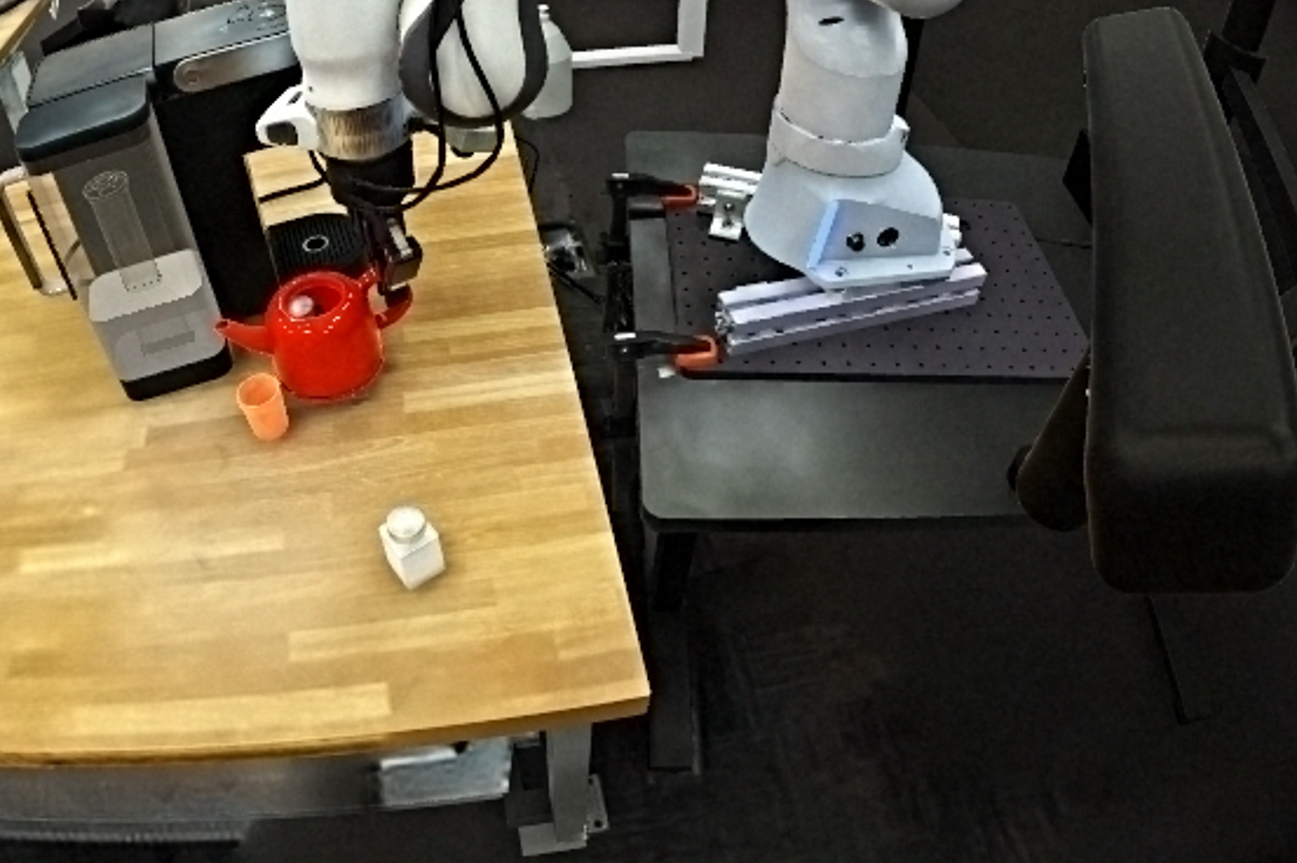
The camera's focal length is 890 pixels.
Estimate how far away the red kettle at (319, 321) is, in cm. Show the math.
Real size ≈ 12.2 cm
Opposite edges: (295, 279), (359, 391)
Size in pixels = √((359 - 295)² + (391 - 279)²) = 129 px
Depth = focal length × real size / size in pixels = 890 × 12.2 / 129 = 84.2 cm
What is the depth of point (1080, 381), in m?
0.174
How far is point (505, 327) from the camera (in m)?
0.899
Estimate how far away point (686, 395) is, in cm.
81.5
